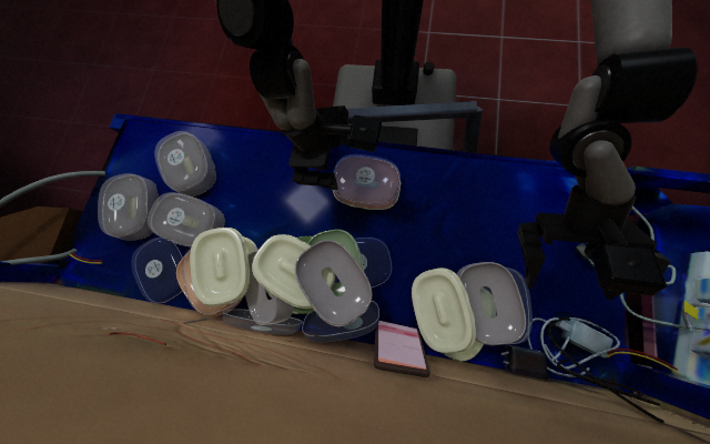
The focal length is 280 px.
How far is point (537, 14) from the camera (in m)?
1.33
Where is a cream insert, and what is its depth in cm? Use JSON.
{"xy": [219, 260], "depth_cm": 49.6}
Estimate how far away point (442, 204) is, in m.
0.56
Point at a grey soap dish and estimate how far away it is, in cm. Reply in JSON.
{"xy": [344, 313], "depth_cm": 43.0}
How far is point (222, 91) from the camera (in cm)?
137.0
